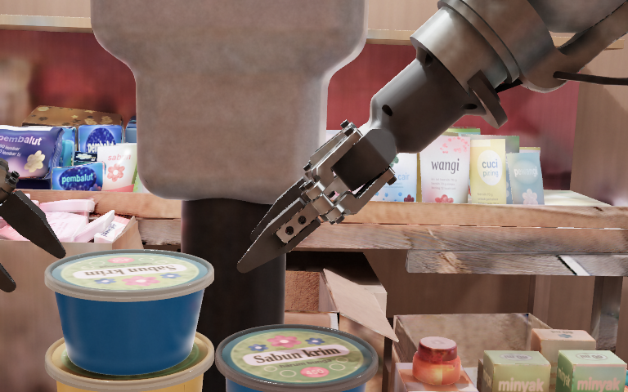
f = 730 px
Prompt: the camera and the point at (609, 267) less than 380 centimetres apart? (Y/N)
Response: Y

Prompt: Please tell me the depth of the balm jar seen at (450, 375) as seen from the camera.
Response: 51.2 centimetres

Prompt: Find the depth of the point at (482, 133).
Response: 219.5 centimetres

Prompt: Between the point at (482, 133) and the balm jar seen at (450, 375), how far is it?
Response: 176.0 centimetres

